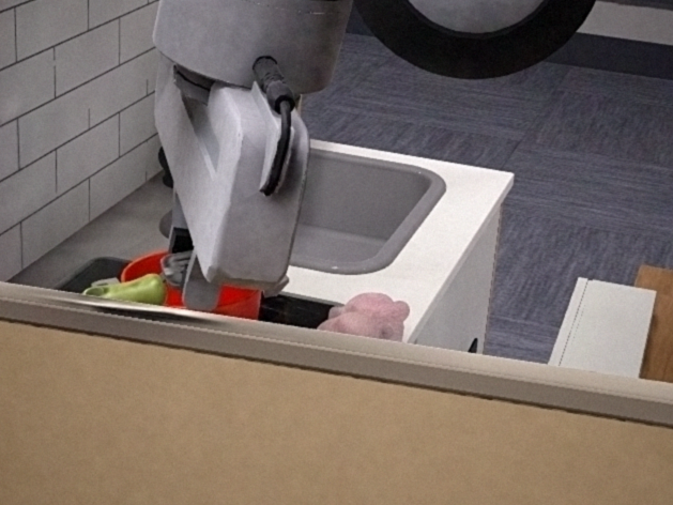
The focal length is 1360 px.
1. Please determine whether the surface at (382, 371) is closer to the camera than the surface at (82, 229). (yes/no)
Yes
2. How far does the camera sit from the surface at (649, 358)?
I'd estimate 38.2 inches.
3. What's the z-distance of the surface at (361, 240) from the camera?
46.2 inches or so.
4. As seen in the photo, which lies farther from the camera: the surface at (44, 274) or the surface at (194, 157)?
The surface at (44, 274) is farther.
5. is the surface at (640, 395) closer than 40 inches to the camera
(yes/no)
Yes
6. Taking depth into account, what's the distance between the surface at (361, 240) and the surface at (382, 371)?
25.7 inches or so.
